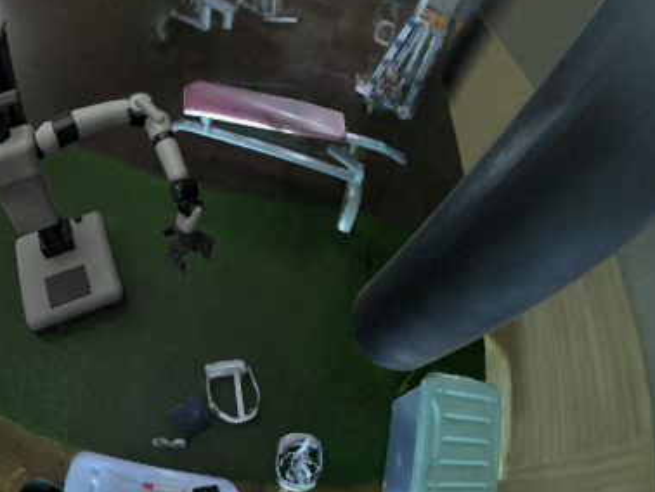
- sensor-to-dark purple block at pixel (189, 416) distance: 1.24 meters
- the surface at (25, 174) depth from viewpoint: 0.74 meters
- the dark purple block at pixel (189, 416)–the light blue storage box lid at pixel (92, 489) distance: 0.52 meters
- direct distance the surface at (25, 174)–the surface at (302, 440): 1.41 meters
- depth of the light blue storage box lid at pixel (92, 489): 0.77 meters
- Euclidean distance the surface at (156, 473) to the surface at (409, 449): 0.98 meters
